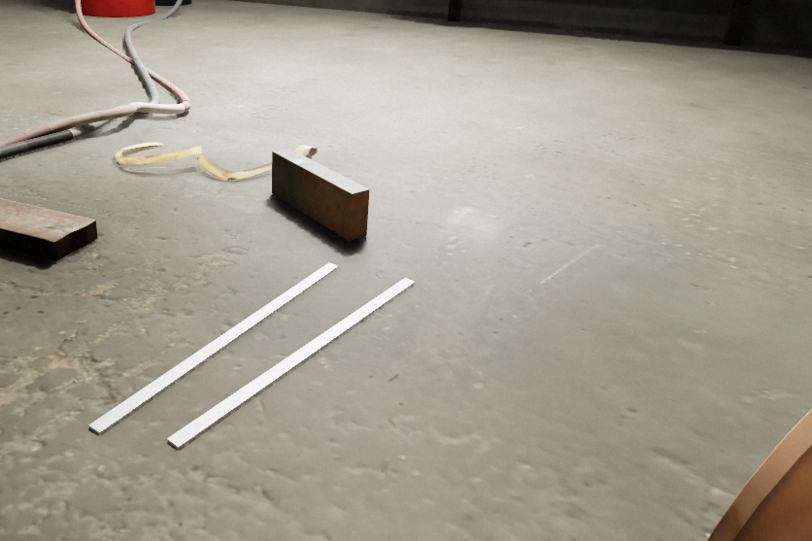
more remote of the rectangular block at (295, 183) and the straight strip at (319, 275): the rectangular block
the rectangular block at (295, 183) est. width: 2.9 in
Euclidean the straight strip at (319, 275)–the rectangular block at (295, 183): 8.0 in
